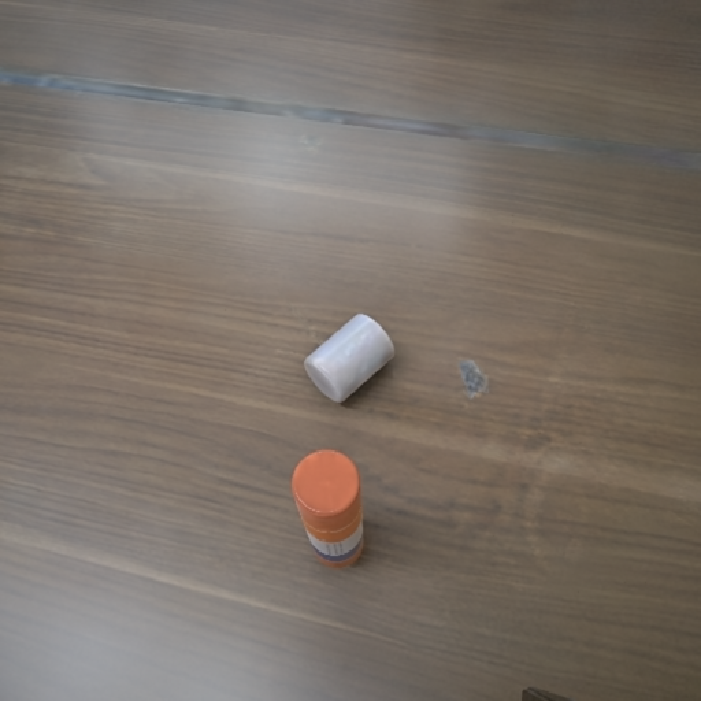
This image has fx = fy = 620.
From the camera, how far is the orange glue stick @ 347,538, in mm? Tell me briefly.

Looks like 276 millimetres.

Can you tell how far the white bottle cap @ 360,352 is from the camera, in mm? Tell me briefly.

Depth: 354 millimetres.

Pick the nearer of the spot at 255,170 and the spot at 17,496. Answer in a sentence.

That's the spot at 17,496.

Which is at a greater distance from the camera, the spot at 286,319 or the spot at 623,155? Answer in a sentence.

I'd go with the spot at 623,155.

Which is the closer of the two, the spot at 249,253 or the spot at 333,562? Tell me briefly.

Closer: the spot at 333,562

